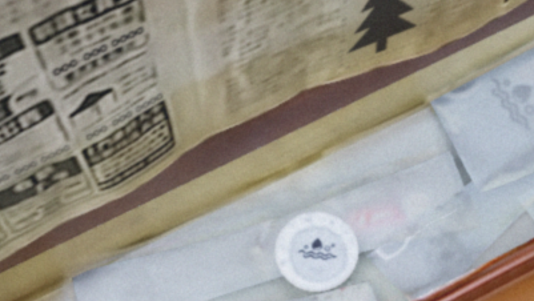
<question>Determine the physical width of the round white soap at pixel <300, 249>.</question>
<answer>0.042 meters.</answer>
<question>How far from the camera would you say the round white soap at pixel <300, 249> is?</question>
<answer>0.566 meters.</answer>
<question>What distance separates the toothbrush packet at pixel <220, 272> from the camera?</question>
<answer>0.568 meters.</answer>
